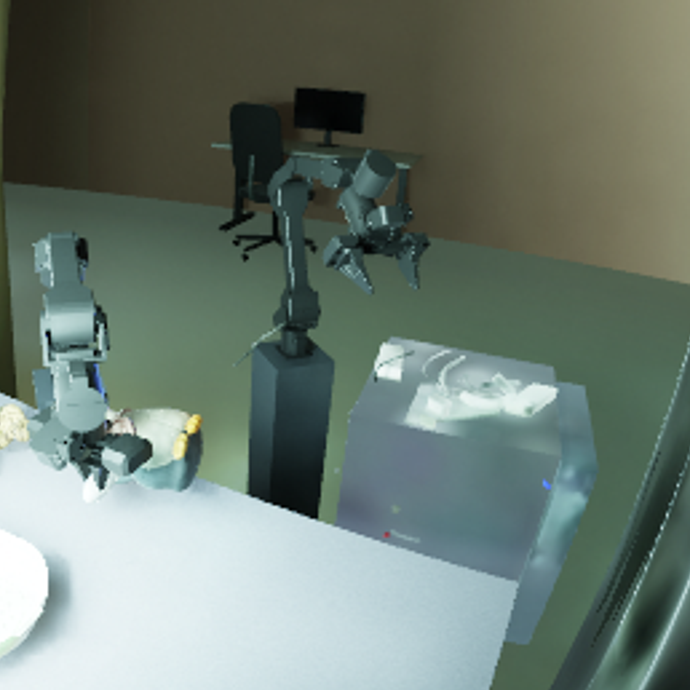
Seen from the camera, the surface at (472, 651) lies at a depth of 71.3cm.
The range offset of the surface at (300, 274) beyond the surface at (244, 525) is 46.7cm.
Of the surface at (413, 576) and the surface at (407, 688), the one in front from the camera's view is the surface at (407, 688).
